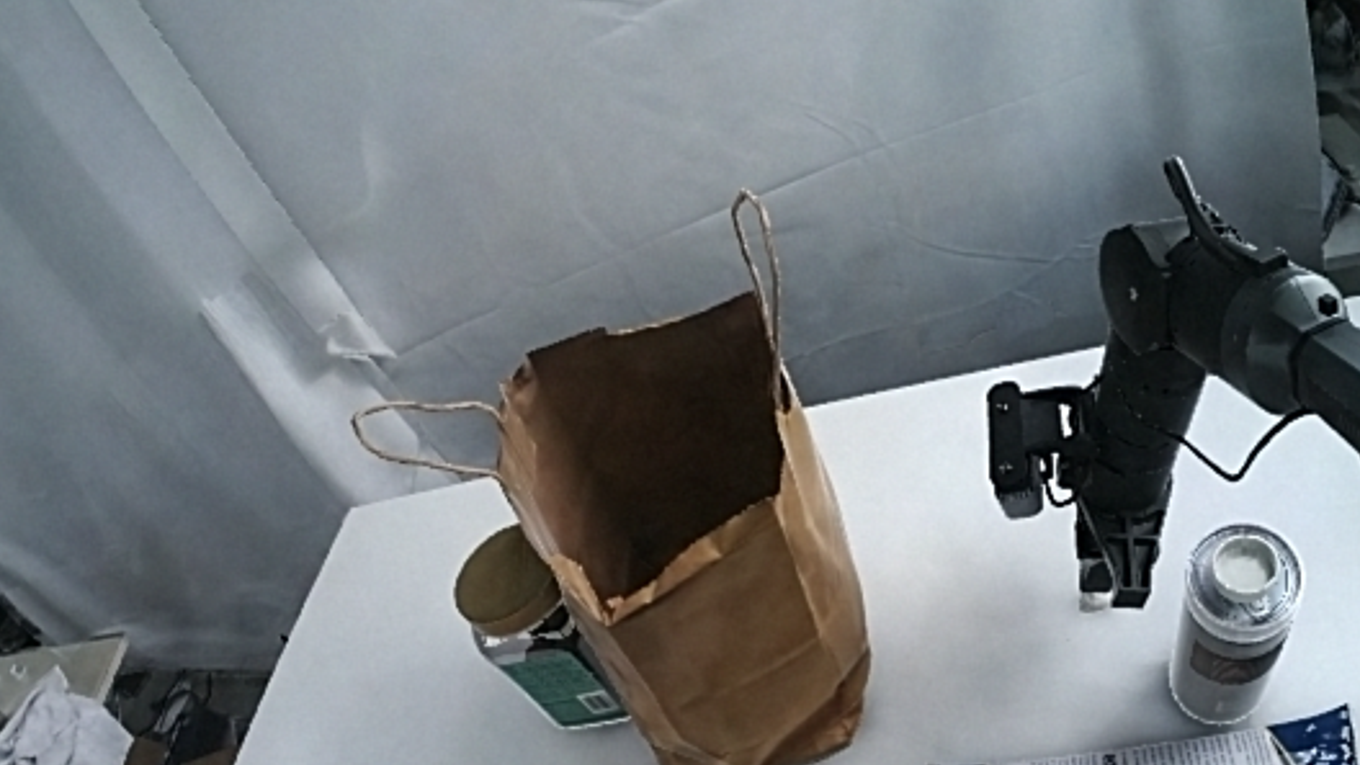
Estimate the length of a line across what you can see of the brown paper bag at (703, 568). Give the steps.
Real size ~ 33.7 cm
Opposite edges: (569, 337), (815, 762)
Size in the image = sqrt((815 - 569)**2 + (762 - 337)**2) = 491 px
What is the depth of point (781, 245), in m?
0.889
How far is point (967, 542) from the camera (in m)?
0.604
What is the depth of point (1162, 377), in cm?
32.9
